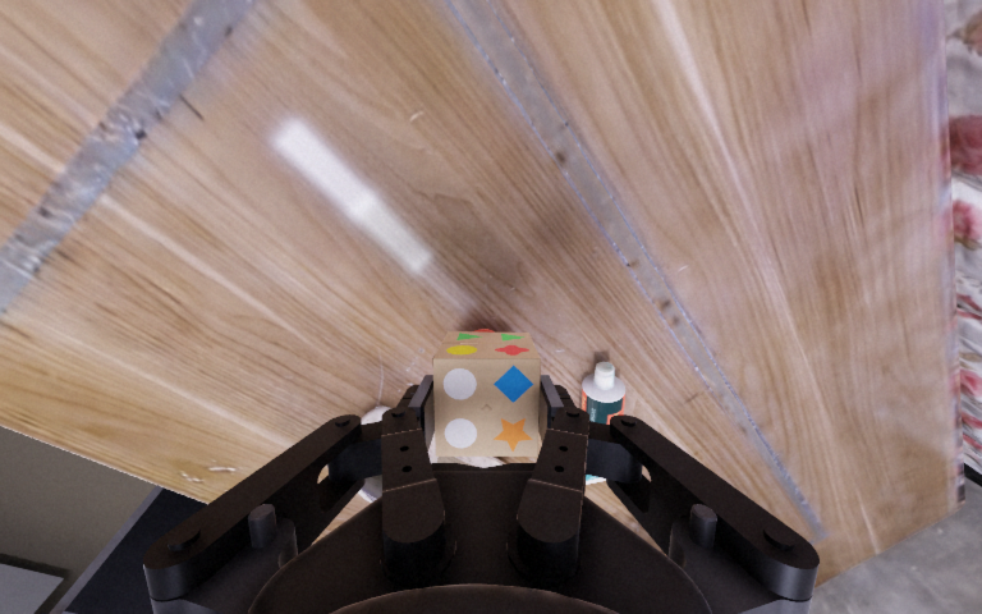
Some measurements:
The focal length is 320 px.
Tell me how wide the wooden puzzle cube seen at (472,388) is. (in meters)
I'd put it at 0.048 m.
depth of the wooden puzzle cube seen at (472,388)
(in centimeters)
The camera is 14.4 cm from the wooden puzzle cube seen at (472,388).
